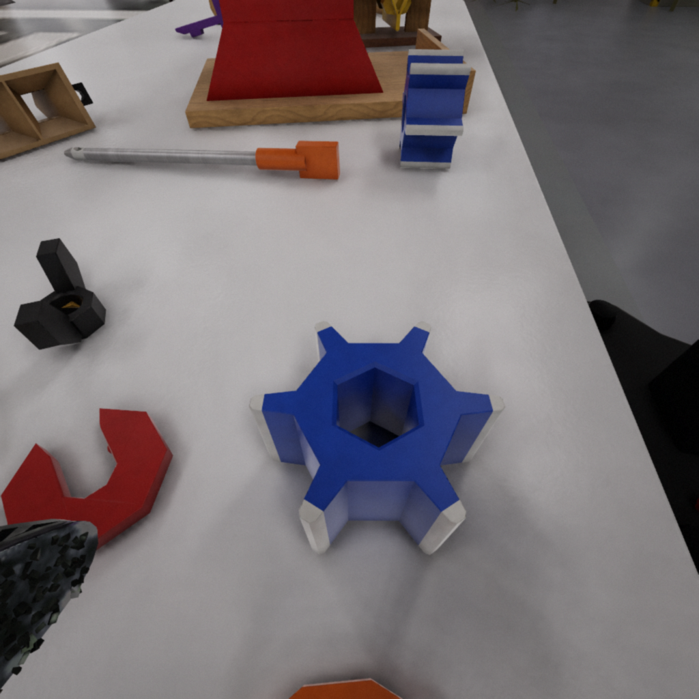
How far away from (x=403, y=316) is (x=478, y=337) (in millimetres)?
36

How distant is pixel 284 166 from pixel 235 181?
3.8 centimetres

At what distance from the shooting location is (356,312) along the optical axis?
177 mm

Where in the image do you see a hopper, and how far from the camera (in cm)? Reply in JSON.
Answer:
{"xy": [67, 113], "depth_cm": 31.1}

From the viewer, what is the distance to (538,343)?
164mm

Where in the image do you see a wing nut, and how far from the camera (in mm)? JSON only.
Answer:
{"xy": [81, 319], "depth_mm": 160}

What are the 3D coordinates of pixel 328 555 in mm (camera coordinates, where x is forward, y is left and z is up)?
(111, 6, -63)

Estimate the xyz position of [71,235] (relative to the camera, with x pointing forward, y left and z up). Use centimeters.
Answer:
(21.9, 16.8, 6.9)

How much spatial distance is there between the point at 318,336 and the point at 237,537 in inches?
2.69

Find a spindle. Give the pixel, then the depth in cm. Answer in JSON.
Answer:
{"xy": [312, 153], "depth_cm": 24.7}

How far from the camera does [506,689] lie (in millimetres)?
92

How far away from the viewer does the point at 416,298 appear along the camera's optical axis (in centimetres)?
18.3

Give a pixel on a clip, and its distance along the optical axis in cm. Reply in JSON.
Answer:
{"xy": [125, 504], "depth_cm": 11.4}

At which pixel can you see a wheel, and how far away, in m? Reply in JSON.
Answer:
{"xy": [446, 420], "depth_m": 0.098}

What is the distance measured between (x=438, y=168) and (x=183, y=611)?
29.0 cm

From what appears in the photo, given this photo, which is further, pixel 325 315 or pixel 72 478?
pixel 325 315

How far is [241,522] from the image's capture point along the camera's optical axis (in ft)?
0.38

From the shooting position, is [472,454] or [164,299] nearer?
[472,454]

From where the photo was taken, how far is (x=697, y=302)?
50.64 inches

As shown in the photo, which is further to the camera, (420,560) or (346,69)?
(346,69)

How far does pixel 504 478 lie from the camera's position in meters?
0.13

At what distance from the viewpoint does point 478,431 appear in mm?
110
